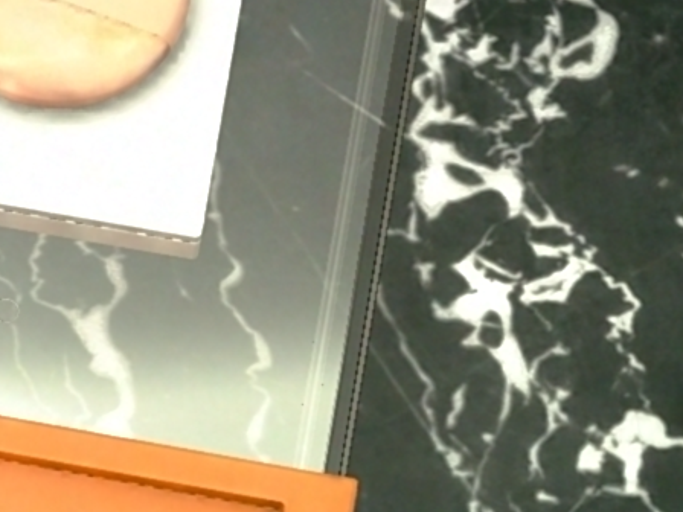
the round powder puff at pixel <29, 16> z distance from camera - 1.30m
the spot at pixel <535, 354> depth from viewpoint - 1.47m
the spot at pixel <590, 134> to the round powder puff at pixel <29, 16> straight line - 0.24m
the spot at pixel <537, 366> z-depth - 1.47m
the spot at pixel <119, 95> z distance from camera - 1.30m
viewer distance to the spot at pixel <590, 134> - 1.50m
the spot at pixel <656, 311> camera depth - 1.48m
